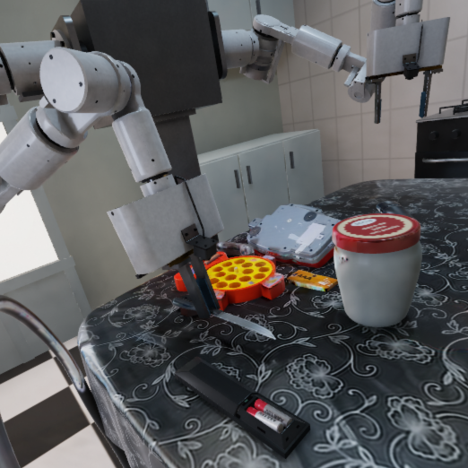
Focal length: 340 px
[request] Would you mind estimating how wide the remote control at [212, 384] is?
A) 6.5 cm
B) 4.1 cm
C) 10.3 cm
[reply] B)
[request] Roughly how far is the jar at [373, 284] from the remote control at [212, 384] in the actual scene?
A) 23.0 cm
B) 37.4 cm
[reply] A)
